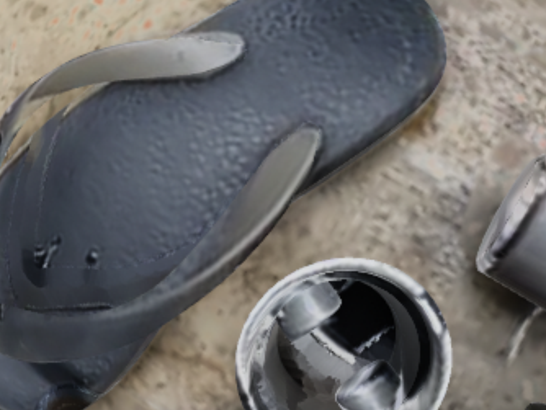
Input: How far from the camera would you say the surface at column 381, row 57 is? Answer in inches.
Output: 6.5
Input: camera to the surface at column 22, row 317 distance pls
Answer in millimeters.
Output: 142
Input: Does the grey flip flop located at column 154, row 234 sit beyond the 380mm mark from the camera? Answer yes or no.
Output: no
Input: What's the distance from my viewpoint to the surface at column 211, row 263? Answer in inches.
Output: 5.4
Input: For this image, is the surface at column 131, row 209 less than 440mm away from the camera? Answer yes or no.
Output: yes
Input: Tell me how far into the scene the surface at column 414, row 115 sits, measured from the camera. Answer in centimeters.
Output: 17.0
